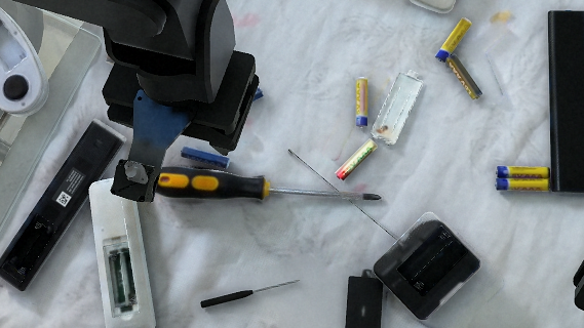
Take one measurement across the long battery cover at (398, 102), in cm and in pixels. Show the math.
True span ~ 6.6 cm
Edges: (381, 139), (414, 71)
Span in pixels = sqrt((414 - 381)**2 + (139 - 71)**2) = 76 px
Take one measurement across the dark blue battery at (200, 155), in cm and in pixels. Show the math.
True span ~ 4.5 cm
Edges: (181, 150), (228, 163)
Span in pixels = sqrt((228 - 181)**2 + (163 - 150)**2) = 49 px
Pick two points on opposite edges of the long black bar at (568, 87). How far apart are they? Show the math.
True span ~ 15.9 cm
Edges: (566, 10), (572, 192)
Span in pixels = sqrt((572 - 566)**2 + (192 - 10)**2) = 182 px
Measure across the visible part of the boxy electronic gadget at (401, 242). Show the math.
True span ~ 6.8 cm
Edges: (373, 270), (433, 213)
Span in pixels = sqrt((433 - 373)**2 + (270 - 213)**2) = 83 px
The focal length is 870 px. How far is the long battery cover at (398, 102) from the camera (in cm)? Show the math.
Depth = focal length * true span / span in pixels = 870 * 6.6 / 76 = 75.6 cm
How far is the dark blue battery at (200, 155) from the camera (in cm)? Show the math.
Depth = focal length * true span / span in pixels = 870 * 4.5 / 49 = 79.9 cm
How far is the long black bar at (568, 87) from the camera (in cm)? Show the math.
Depth = focal length * true span / span in pixels = 870 * 15.9 / 182 = 76.0 cm
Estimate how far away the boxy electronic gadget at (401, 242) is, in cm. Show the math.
Depth = focal length * true span / span in pixels = 870 * 6.8 / 83 = 71.3 cm
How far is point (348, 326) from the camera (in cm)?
72.9
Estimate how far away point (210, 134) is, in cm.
64.3
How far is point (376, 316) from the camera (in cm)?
72.8
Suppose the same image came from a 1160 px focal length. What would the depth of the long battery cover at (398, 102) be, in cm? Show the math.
Depth = focal length * true span / span in pixels = 1160 * 6.6 / 76 = 100.7 cm
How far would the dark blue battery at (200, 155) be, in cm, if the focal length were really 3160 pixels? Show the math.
Depth = focal length * true span / span in pixels = 3160 * 4.5 / 49 = 290.2 cm
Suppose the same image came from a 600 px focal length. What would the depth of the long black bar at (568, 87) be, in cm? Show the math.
Depth = focal length * true span / span in pixels = 600 * 15.9 / 182 = 52.4 cm
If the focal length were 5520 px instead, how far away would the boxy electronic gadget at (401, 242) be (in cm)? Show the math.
Depth = focal length * true span / span in pixels = 5520 * 6.8 / 83 = 452.2 cm
